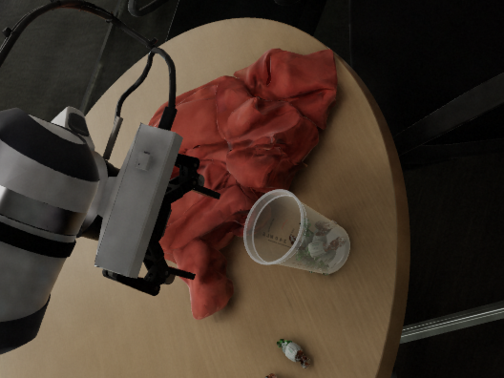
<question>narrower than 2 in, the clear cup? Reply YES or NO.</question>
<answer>NO.</answer>
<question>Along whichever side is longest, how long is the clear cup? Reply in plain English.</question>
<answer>About 5.3 in, I think.</answer>
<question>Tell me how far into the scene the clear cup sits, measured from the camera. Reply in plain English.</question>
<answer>It's roughly 34.7 in from the lens.</answer>
